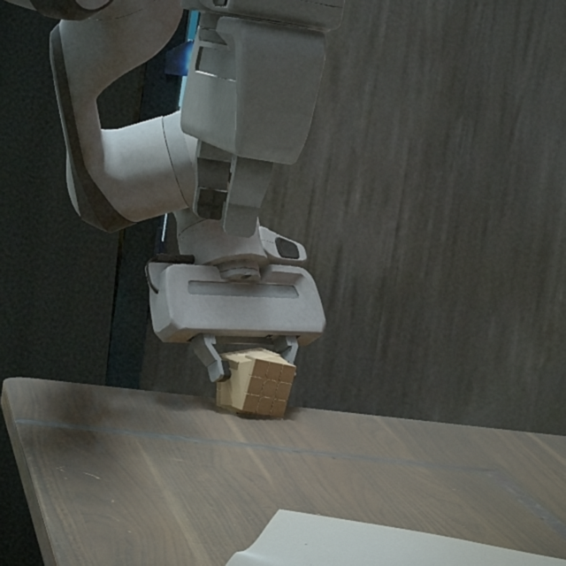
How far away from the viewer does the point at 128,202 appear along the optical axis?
2225 millimetres

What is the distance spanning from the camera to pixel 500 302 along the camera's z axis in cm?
356.0

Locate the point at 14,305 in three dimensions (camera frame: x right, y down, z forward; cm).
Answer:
(-40.4, 3.4, 333.8)

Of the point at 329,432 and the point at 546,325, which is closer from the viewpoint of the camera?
the point at 329,432

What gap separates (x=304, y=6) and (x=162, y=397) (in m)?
1.119

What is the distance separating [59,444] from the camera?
1994 millimetres

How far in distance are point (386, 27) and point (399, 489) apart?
1534 mm

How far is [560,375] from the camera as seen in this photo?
3606 millimetres

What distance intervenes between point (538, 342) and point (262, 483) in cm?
168.8

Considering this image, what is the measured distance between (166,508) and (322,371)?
171.6cm

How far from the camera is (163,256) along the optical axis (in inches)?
88.79

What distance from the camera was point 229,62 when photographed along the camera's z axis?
126.4cm

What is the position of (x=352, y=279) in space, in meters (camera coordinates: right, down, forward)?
(0.110, -0.005, 3.502)

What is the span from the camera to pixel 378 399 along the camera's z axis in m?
3.550

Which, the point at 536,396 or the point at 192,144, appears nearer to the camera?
the point at 192,144

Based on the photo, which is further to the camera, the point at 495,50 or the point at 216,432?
the point at 495,50

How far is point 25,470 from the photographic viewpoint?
191.7 centimetres
